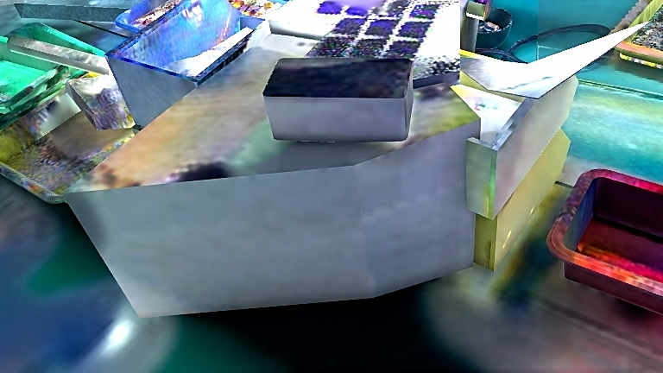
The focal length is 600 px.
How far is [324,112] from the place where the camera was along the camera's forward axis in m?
0.392

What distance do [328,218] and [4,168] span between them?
1.338ft

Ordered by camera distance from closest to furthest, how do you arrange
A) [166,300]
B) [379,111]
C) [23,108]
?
[379,111], [166,300], [23,108]

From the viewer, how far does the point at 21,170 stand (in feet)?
2.225

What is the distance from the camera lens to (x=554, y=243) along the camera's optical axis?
0.454m

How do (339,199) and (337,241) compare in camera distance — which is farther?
(337,241)

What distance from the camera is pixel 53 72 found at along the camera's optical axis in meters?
0.761

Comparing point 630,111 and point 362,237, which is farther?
point 630,111

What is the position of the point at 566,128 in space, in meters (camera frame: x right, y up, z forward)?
(0.239, 0.059, 0.607)

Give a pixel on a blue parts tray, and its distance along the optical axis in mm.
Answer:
(132,15), 872 mm

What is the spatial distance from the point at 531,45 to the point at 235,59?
1.293ft

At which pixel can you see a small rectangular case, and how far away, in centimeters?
[332, 114], 39.2 centimeters

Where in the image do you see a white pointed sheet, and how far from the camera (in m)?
[528,79], 0.414 m

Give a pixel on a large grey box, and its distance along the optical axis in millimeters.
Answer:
[186,221], 427 millimeters

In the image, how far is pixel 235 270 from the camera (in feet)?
1.532

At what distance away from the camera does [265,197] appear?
411 millimetres

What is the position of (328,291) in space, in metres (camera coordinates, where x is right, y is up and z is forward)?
(-0.002, -0.086, 0.487)

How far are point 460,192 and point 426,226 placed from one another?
0.125 feet

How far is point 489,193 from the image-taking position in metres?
0.424

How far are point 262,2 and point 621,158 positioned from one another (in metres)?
0.533

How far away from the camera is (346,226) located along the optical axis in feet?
1.420
